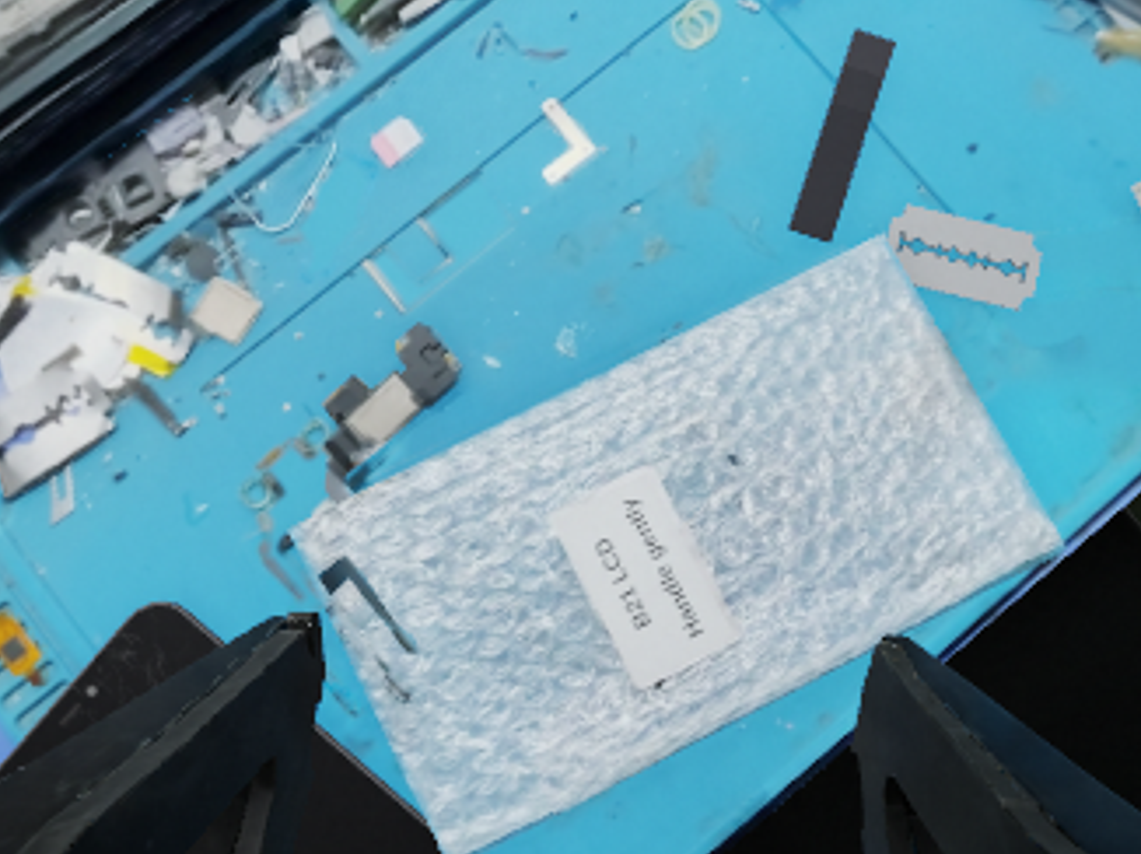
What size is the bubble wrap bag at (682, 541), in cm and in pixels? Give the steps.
Real span ≈ 17.4 cm
Endpoints: (367, 699), (976, 395)
Span in the image = √((976 − 367)² + (699 − 395)²) = 681 px
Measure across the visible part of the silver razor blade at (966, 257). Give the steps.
Real span ≈ 4.2 cm
Endpoints: (885, 238), (1038, 275)
Span in the image = √((1038 − 885)² + (275 − 238)²) = 157 px
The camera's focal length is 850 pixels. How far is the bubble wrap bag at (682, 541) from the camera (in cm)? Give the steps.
Distance = focal length × real span / span in the image = 850 × 17.4 / 681 = 21.7 cm
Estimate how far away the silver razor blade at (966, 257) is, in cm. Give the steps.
Distance = focal length × real span / span in the image = 850 × 4.2 / 157 = 22.7 cm
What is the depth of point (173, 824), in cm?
6.2
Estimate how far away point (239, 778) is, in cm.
7.3
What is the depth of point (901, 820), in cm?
8.1
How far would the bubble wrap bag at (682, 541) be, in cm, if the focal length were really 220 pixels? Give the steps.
Distance = focal length × real span / span in the image = 220 × 17.4 / 681 = 5.6 cm
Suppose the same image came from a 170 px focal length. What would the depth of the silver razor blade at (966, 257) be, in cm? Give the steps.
Distance = focal length × real span / span in the image = 170 × 4.2 / 157 = 4.5 cm
